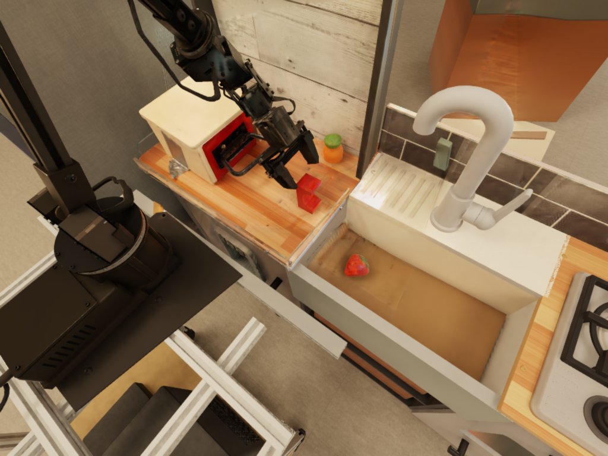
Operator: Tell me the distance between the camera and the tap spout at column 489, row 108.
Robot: 12.3 inches.
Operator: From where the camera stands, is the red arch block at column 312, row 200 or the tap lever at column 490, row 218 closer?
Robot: The tap lever, it seems.
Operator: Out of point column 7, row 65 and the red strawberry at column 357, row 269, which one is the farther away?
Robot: Looks like the red strawberry at column 357, row 269.
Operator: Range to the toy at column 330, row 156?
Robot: Looks like 21.9 inches.
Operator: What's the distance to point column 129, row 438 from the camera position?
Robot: I'd say 17.3 inches.
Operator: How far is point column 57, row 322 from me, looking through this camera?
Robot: Estimated at 12.7 inches.
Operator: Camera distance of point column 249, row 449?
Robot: About 20.1 inches.
